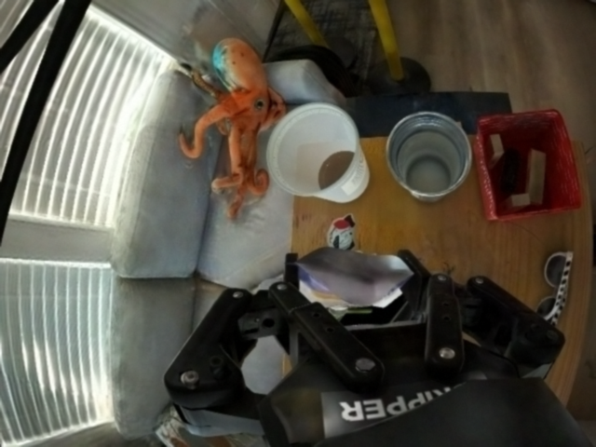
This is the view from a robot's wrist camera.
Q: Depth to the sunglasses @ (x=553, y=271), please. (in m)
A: It's roughly 0.286 m from the lens.
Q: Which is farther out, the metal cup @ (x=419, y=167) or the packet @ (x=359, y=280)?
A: Probably the metal cup.
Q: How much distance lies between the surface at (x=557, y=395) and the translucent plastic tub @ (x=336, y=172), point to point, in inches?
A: Roughly 20.9 in in a straight line.
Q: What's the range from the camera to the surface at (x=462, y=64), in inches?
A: Around 47.4 in.
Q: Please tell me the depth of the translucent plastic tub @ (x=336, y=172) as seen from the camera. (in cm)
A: The camera is 45.3 cm from the translucent plastic tub @ (x=336, y=172).
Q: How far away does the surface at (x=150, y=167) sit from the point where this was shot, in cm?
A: Approximately 98.3 cm.
